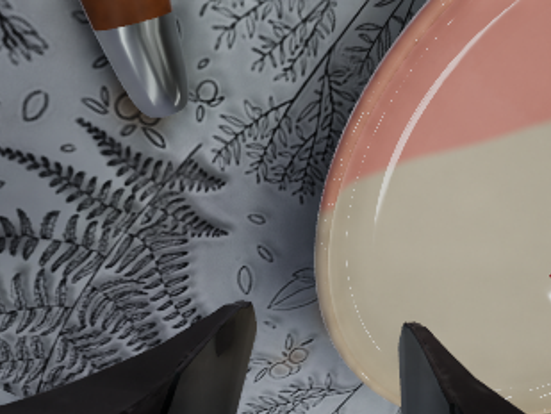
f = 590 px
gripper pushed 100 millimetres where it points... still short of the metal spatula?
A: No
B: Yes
A: No
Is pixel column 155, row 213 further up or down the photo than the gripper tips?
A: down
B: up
B: up
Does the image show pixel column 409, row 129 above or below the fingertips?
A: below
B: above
B: above
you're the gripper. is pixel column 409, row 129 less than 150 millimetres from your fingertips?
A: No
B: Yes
B: Yes
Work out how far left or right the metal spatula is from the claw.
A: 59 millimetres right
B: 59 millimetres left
B: 59 millimetres left
